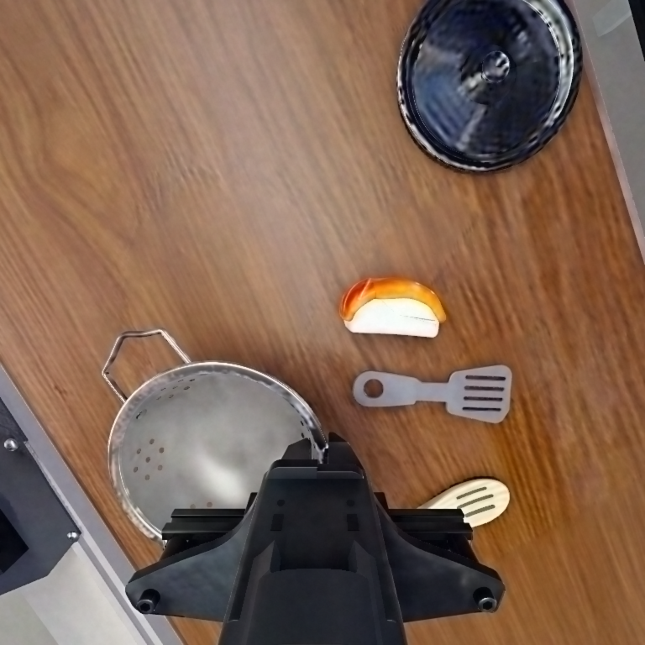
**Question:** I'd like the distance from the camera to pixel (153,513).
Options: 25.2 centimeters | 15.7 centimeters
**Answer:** 15.7 centimeters

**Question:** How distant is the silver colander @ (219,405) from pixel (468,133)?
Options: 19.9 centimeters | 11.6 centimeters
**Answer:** 19.9 centimeters

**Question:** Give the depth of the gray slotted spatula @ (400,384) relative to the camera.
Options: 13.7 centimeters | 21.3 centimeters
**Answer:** 21.3 centimeters

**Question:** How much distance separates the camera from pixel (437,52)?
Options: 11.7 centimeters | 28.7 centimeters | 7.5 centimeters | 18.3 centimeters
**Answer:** 18.3 centimeters

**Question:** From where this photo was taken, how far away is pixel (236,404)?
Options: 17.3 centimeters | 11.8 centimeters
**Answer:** 17.3 centimeters

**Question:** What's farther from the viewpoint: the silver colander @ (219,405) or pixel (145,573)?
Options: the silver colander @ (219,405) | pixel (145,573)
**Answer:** the silver colander @ (219,405)

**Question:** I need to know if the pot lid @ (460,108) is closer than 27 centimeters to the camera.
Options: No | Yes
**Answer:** Yes

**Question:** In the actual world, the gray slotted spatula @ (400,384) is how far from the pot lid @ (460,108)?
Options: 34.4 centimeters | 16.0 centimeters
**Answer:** 16.0 centimeters

